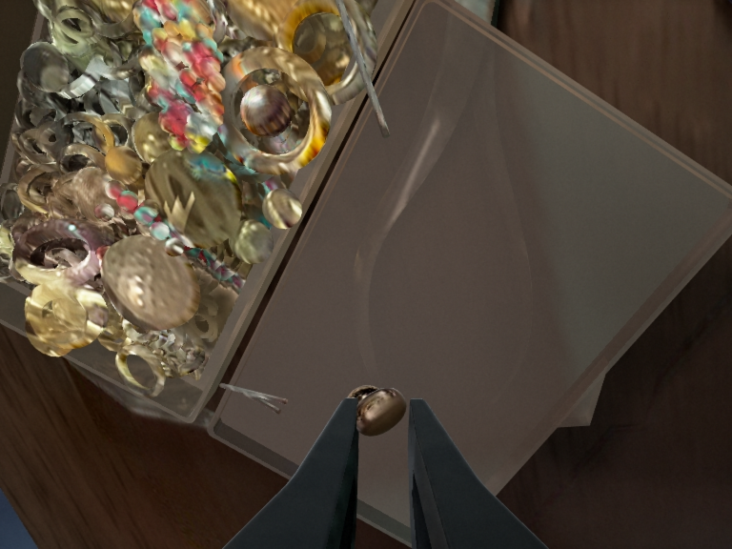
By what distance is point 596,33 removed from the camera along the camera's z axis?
0.12 m

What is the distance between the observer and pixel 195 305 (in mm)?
132

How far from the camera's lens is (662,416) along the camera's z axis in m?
0.15

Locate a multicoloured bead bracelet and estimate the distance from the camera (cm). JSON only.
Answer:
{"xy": [192, 35], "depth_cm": 10.2}

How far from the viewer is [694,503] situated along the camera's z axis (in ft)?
0.53

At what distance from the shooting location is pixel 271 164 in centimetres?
11.8

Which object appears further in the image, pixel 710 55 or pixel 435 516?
pixel 710 55

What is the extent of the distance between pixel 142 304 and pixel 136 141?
4.2cm

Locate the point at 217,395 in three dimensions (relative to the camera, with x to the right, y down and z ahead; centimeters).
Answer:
(-5.2, 4.2, 17.3)

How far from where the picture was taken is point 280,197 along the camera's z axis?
0.12m

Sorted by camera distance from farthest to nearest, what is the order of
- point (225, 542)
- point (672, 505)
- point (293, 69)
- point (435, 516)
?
point (225, 542)
point (672, 505)
point (293, 69)
point (435, 516)

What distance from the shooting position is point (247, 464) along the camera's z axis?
18.2 centimetres

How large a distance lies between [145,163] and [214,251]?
3.0 cm

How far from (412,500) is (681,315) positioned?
0.325ft

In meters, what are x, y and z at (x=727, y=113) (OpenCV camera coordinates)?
(0.090, -0.040, 0.122)

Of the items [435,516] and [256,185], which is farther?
[256,185]

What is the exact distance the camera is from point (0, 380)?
0.603 ft

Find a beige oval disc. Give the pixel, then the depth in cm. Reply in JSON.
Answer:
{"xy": [164, 282], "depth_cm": 12.9}

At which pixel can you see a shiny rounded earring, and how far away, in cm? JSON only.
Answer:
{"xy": [379, 412], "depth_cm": 9.5}
